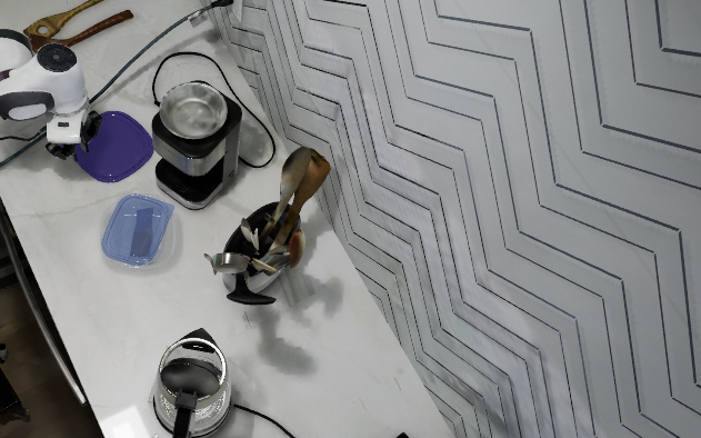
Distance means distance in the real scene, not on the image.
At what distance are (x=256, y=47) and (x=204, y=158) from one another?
35.4cm

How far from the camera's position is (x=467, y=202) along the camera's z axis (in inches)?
55.48

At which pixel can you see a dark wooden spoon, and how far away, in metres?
(122, 16), 2.182 metres

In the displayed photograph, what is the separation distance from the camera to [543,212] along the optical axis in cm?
122.5

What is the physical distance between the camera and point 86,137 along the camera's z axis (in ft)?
6.129

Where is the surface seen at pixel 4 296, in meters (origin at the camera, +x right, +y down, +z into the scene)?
(-1.089, 0.244, 2.764)

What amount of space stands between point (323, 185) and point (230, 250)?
263 mm

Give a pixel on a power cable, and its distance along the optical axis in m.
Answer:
(196, 21), 1.981 m

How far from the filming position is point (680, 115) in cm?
92.4

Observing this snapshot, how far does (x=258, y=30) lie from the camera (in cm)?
194.9

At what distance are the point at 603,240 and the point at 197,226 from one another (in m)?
1.079

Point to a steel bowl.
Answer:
(199, 115)

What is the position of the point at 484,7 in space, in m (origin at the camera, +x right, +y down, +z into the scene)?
(0.175, -0.275, 1.153)

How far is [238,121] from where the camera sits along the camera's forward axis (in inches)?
71.93

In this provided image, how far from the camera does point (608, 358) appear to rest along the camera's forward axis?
1229 mm

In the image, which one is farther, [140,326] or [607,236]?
[140,326]

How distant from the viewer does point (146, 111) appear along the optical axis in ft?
6.844

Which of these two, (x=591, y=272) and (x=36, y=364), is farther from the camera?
(x=36, y=364)

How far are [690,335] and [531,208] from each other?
0.285 metres

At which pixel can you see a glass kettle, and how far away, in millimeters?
(204,404), 1601 millimeters

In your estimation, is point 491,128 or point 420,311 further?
point 420,311
